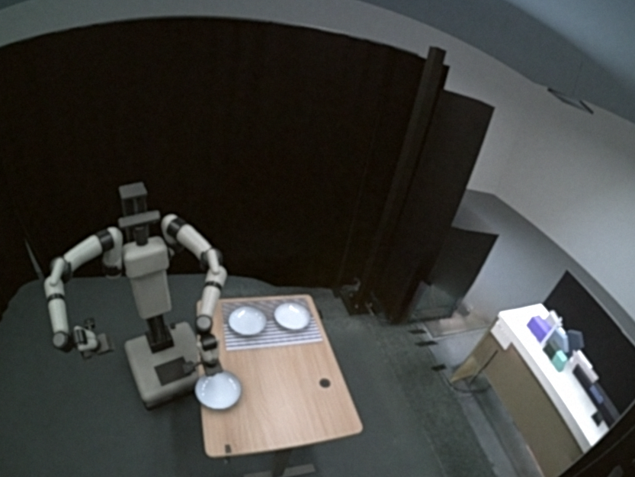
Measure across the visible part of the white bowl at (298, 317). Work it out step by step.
Physical span ≈ 17.9 cm
Edges: (274, 316), (311, 316)
Span in the image = 311 - 274 = 37 px
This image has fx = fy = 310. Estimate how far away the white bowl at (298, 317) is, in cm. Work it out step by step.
Distance = focal length · physical span / span in the image = 310 · 17.9 / 37 = 150.0 cm
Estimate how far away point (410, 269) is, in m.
2.326
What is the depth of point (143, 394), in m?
1.489
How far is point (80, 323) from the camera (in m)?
1.946
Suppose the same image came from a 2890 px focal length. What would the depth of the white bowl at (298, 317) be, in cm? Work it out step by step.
Distance = focal length · physical span / span in the image = 2890 · 17.9 / 37 = 1398.1 cm
